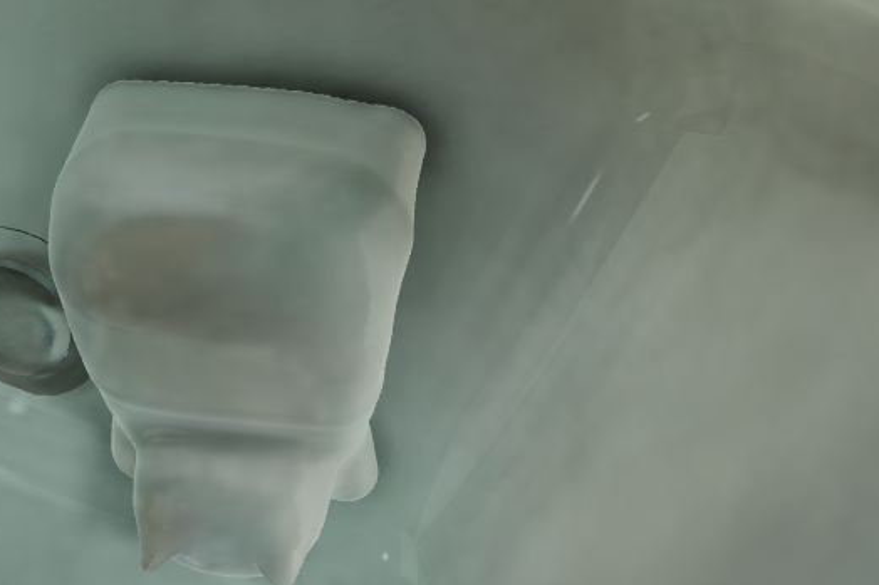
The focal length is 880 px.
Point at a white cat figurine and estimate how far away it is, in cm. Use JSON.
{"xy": [202, 324], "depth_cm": 18.4}
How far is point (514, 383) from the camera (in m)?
0.280
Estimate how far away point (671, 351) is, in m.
0.231
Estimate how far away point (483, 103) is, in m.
0.243
